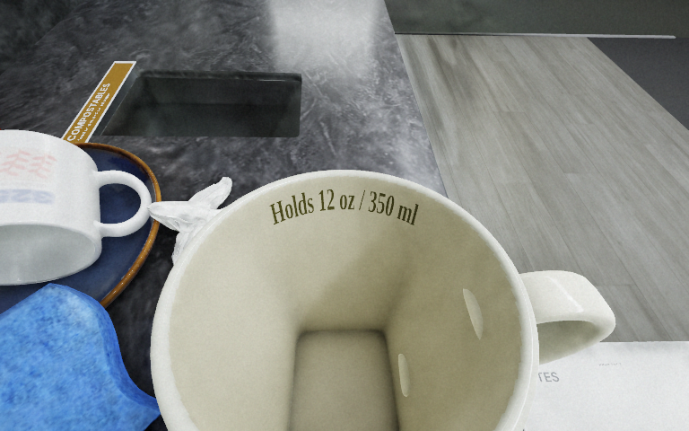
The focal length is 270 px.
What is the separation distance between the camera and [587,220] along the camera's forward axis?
138.6 cm

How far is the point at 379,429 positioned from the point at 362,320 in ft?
0.16

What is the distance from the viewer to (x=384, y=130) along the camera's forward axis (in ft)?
1.20

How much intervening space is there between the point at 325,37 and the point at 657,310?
1700 millimetres

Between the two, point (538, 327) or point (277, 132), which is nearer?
point (538, 327)

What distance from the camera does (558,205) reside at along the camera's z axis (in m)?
1.43

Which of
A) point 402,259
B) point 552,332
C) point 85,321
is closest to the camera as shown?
point 552,332

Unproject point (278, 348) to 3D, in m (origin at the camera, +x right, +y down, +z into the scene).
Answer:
(-0.032, 0.065, 0.131)

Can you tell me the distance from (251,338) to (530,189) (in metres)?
1.75

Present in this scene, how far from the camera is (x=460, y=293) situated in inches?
3.61

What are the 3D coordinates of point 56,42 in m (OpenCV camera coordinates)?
(-0.465, -0.279, 0.431)

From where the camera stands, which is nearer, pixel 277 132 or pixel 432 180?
pixel 432 180

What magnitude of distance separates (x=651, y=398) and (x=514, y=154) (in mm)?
1579

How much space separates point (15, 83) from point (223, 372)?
0.56m

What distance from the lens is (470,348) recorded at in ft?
0.27

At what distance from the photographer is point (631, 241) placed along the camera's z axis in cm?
133.3

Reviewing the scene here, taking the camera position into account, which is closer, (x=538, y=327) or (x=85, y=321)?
(x=538, y=327)

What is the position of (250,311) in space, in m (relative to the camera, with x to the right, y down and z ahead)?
(-0.038, 0.038, 0.107)

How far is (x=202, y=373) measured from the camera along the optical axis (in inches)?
2.69

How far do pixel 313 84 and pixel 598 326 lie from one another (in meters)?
0.43

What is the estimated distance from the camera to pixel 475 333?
0.266 ft

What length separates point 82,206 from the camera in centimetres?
21.1

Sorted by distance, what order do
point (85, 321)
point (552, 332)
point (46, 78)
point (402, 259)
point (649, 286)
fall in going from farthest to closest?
point (649, 286)
point (46, 78)
point (85, 321)
point (402, 259)
point (552, 332)
